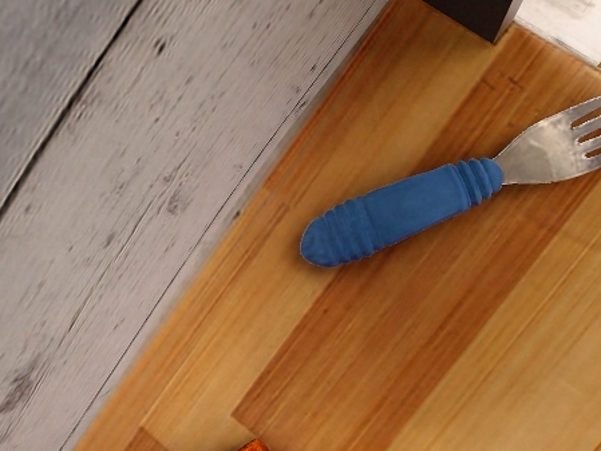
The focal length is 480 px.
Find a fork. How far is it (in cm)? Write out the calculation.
Pixel: (347, 226)
Endpoints: (300, 252), (578, 140)
Span in pixels = sqrt((578 - 300)^2 + (252 - 140)^2) = 300 px
Real span: about 11.6 cm
Distance = focal length * real span / span in pixels = 480 * 11.6 / 300 = 18.6 cm
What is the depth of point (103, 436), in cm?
22.2
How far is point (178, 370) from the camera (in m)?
0.22
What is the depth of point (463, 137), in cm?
19.5
